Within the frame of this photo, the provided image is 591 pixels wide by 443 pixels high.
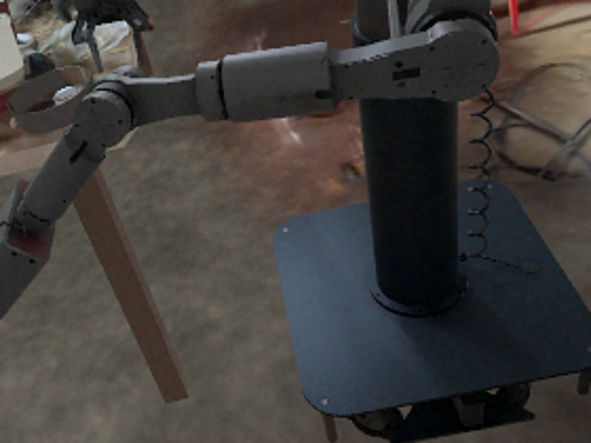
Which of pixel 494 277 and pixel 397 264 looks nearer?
pixel 397 264

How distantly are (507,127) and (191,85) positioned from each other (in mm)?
1740

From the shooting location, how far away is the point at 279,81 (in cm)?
55.0

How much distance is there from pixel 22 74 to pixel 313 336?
71.1cm

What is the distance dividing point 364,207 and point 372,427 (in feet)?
1.559

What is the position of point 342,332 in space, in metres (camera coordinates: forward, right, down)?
(1.336, 0.088, 0.210)

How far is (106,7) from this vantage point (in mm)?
1009

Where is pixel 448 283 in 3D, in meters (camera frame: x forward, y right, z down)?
(1.327, 0.281, 0.115)

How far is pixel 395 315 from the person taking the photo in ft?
4.428

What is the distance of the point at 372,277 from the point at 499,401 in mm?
322

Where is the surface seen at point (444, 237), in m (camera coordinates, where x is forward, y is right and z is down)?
(1.240, 0.256, 0.027)

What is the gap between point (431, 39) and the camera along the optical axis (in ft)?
1.777

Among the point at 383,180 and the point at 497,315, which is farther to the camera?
the point at 497,315

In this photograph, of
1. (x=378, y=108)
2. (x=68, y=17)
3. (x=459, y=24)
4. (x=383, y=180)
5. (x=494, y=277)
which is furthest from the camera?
(x=494, y=277)

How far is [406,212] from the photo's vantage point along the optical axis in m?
1.185

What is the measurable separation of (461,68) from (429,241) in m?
0.705

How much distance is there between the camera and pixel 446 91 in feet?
1.847

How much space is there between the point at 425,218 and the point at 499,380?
11.88 inches

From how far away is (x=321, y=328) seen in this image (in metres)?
1.350

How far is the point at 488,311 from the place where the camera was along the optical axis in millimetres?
1328

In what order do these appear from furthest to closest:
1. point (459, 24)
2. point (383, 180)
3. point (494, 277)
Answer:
point (494, 277) → point (383, 180) → point (459, 24)

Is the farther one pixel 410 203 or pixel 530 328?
pixel 530 328

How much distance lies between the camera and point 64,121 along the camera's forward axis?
0.974m
